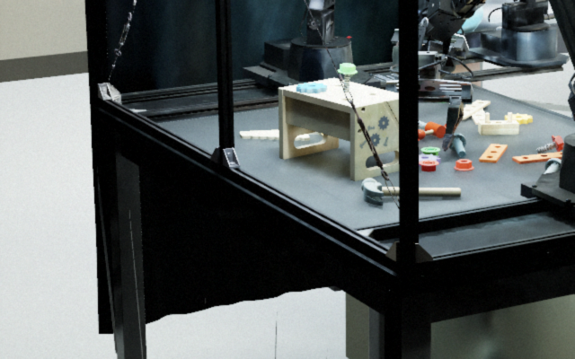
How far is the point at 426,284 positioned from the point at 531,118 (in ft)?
2.999

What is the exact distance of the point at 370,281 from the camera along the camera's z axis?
2328 millimetres

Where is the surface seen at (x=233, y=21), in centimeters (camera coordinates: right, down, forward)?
(-11.5, -33.5, 337.8)

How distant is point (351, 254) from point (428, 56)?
1.740 ft

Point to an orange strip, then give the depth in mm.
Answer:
(494, 153), 2800 mm

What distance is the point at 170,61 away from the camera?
3325 millimetres

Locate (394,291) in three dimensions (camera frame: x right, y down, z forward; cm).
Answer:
(14.8, 15.5, 220.8)

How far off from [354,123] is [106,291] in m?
0.935

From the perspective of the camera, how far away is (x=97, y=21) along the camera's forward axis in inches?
125.04

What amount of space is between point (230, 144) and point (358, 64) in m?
0.908

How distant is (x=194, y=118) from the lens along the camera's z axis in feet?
10.267

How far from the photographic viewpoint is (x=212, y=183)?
273.6cm

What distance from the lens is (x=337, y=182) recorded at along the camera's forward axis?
2660 mm

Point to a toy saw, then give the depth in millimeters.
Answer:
[258, 134], 2964 millimeters

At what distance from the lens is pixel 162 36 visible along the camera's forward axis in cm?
328.2

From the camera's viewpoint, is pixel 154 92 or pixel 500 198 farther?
pixel 154 92

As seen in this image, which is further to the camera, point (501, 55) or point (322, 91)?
point (501, 55)

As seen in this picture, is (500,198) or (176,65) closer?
(500,198)

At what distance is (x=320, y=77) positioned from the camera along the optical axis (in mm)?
3229
